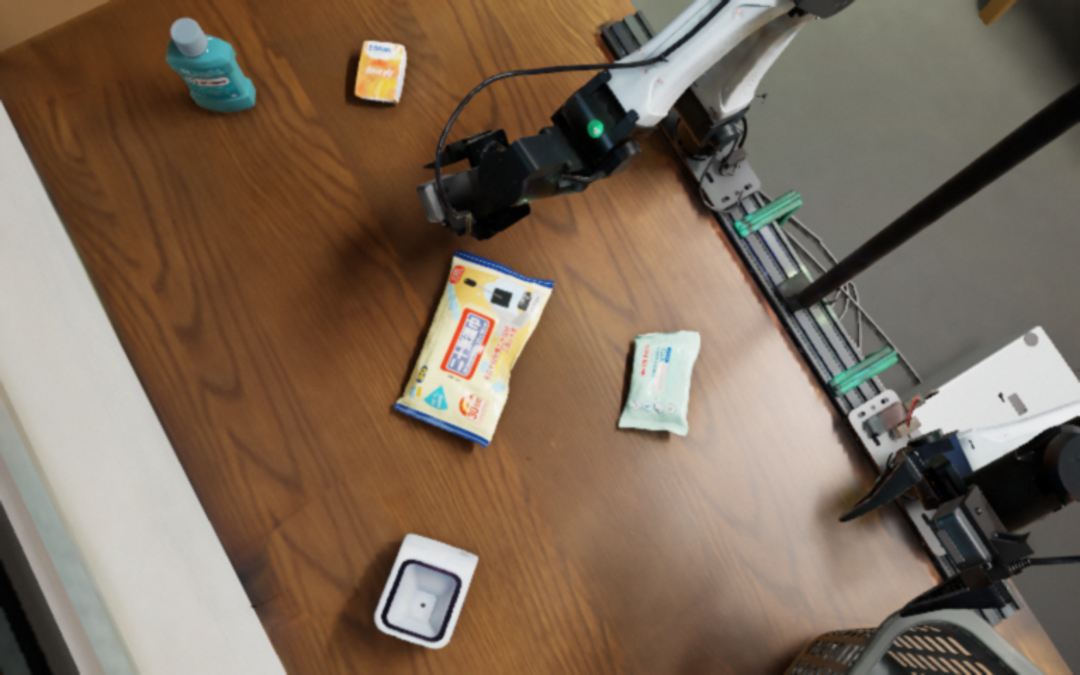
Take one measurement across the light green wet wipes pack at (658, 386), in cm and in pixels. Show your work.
Physical span ≈ 12.4 cm
Edge pixels: (652, 430), (667, 333)
Span in the image = √((667 − 652)² + (430 − 333)²) = 98 px
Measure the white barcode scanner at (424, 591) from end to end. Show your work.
Physical span ≈ 12.0 cm
Edge pixels: (407, 640), (442, 542)
Span in the image = √((442 − 407)² + (640 − 542)²) = 104 px
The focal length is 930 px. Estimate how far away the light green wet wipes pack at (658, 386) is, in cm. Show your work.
Distance from the camera = focal length × physical span ÷ span in the image = 930 × 12.4 ÷ 98 = 117.7 cm
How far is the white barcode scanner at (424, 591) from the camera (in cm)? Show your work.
Distance from the camera = focal length × physical span ÷ span in the image = 930 × 12.0 ÷ 104 = 107.3 cm
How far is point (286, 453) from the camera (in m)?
1.136
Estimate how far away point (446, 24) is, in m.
1.261
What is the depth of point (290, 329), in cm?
116.7
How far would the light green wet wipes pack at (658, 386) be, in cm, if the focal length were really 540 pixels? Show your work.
Distance from the camera = focal length × physical span ÷ span in the image = 540 × 12.4 ÷ 98 = 68.3 cm
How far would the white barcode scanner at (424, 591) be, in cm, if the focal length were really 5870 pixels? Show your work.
Distance from the camera = focal length × physical span ÷ span in the image = 5870 × 12.0 ÷ 104 = 677.3 cm
